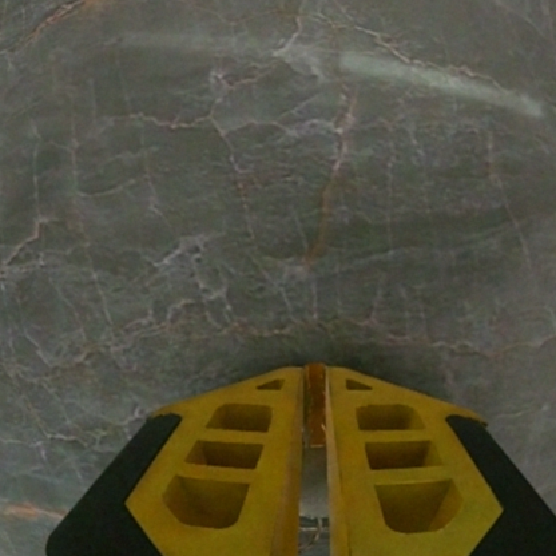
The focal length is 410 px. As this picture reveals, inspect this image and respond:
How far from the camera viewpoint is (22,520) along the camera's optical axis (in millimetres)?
118

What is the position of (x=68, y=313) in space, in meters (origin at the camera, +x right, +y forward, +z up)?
(-0.059, 0.105, -0.010)

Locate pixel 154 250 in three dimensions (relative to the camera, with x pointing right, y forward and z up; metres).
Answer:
(-0.031, 0.100, 0.007)

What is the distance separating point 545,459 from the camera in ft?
0.31

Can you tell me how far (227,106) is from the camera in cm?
9.5

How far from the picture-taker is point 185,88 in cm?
9.5

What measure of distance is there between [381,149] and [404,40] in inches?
1.20

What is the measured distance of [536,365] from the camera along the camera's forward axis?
93 mm

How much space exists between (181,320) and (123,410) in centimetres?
3.3

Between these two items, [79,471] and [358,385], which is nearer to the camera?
[358,385]

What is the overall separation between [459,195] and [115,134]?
0.09 meters

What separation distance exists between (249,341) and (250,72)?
0.07 m

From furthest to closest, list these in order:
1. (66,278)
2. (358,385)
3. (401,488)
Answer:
(66,278), (358,385), (401,488)

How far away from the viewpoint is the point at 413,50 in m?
0.09

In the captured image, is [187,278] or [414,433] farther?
[187,278]

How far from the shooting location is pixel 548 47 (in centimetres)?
8.4

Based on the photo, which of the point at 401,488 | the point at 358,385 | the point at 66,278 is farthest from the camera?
the point at 66,278

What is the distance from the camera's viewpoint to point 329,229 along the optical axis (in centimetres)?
9.5

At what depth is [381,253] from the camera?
9.5 centimetres

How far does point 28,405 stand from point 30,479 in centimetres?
3.1

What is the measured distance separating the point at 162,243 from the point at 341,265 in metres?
0.04

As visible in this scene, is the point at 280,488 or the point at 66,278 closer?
the point at 280,488

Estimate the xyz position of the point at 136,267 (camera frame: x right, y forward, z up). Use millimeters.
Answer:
(-36, 101, 2)
